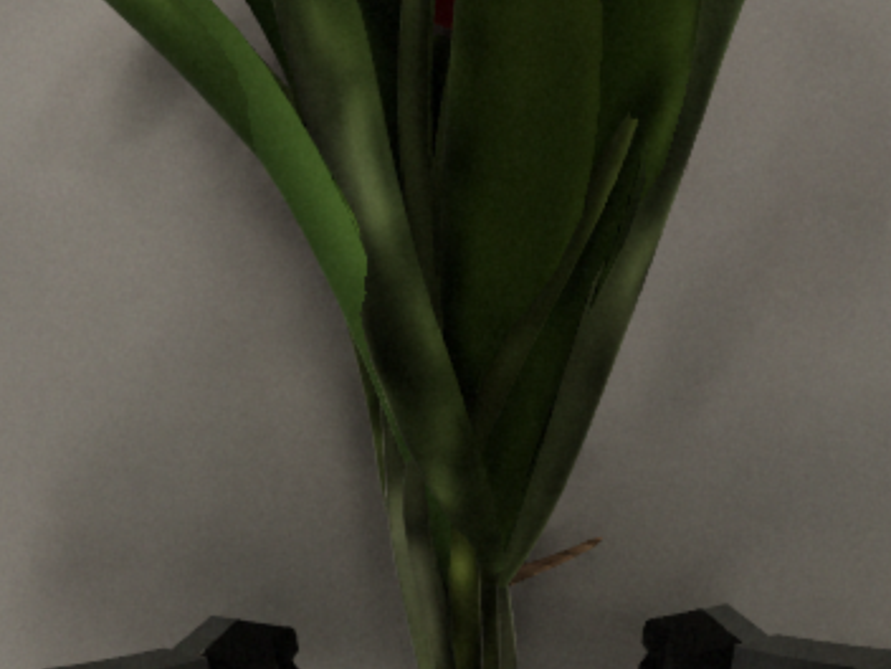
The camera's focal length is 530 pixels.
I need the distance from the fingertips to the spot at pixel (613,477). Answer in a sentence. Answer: I estimate 6.5 centimetres.
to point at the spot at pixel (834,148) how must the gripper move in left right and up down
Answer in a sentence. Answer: I'd say 12.3 centimetres to the right and 12.0 centimetres up.
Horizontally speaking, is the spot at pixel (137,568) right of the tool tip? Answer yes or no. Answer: No
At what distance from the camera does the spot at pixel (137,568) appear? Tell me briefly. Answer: About 12.5 centimetres from the camera.
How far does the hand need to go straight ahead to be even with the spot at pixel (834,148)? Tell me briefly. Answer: Roughly 4.7 centimetres ahead of the tips.
